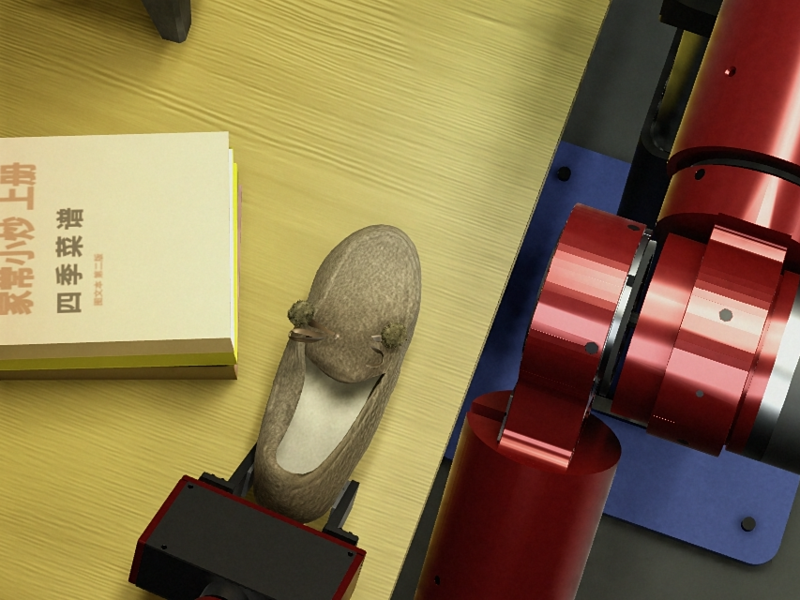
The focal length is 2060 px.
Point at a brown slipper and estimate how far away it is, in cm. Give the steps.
Location: (381, 269)
Endpoints: (283, 352), (393, 390)
Size in the image = sqrt((393 - 283)**2 + (390 - 352)**2) = 116 px
Real size ~ 9.1 cm
Distance = focal length * real size / size in the image = 2060 * 9.1 / 116 = 161.6 cm
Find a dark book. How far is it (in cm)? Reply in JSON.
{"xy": [215, 374], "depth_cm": 165.8}
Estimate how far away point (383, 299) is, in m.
1.601
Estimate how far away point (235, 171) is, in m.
1.683
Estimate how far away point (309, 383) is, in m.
1.610
